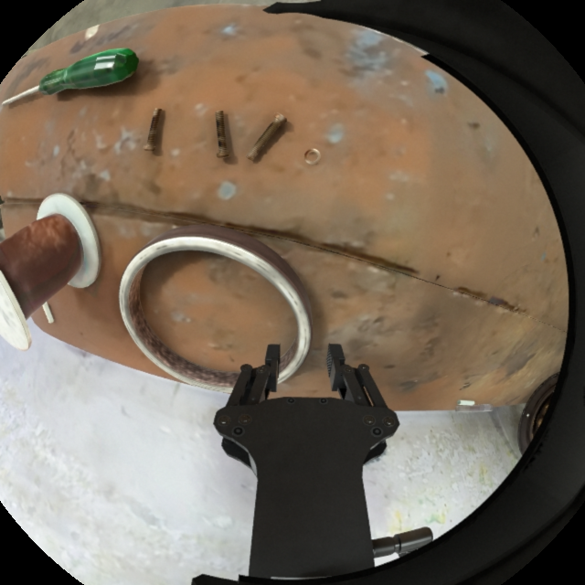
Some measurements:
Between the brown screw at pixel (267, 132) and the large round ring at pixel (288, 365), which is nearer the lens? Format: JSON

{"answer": "brown screw"}

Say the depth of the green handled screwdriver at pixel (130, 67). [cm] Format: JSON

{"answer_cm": 8.0}

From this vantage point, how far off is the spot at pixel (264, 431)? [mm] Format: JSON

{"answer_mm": 99}

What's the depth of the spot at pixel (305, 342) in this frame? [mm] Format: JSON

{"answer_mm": 183}

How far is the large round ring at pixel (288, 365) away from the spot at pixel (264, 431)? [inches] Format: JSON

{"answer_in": 4.0}

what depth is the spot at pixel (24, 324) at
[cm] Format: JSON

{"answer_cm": 8.8}

